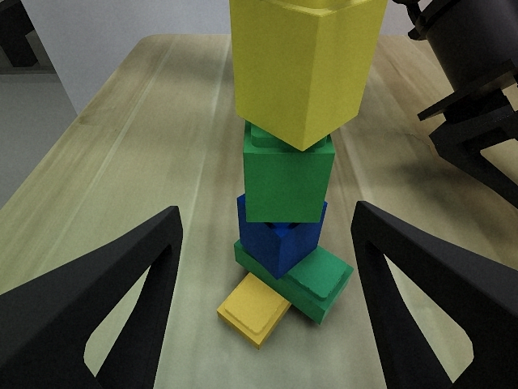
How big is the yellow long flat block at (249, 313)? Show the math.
True span ≈ 3.1 cm
Edge pixels: (236, 332), (270, 287)
Span in the image = √((270 − 236)² + (332 − 287)²) = 56 px
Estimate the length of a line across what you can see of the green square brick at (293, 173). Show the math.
True span ≈ 3.2 cm
Edge pixels: (243, 170), (330, 176)
Span in the image = √((330 − 243)² + (176 − 170)²) = 87 px
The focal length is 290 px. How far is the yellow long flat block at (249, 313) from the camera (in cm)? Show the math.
Depth = focal length × true span ÷ span in the image = 290 × 3.1 ÷ 56 = 16.1 cm
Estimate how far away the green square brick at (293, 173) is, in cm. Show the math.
Depth = focal length × true span ÷ span in the image = 290 × 3.2 ÷ 87 = 10.7 cm
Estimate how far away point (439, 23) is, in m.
0.207
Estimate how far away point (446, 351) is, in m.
0.166
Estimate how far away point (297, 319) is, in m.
0.179
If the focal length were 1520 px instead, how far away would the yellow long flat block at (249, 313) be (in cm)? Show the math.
Depth = focal length × true span ÷ span in the image = 1520 × 3.1 ÷ 56 = 84.1 cm
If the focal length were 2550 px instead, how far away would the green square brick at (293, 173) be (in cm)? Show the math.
Depth = focal length × true span ÷ span in the image = 2550 × 3.2 ÷ 87 = 93.8 cm
